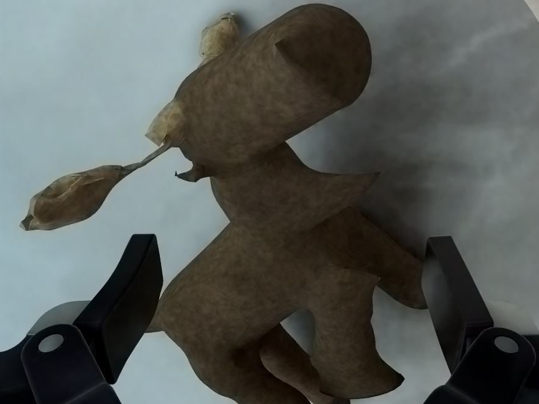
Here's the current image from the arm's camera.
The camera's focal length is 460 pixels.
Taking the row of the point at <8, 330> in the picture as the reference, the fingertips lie above it.
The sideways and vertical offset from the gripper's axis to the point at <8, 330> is 19.4 cm left and 14.2 cm down.
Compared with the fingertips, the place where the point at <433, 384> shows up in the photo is lower.
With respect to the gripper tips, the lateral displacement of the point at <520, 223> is 10.2 cm right.
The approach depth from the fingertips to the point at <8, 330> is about 9.5 cm.
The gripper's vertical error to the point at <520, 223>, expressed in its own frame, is 2.5 cm down.
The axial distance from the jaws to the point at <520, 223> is 4.4 cm.
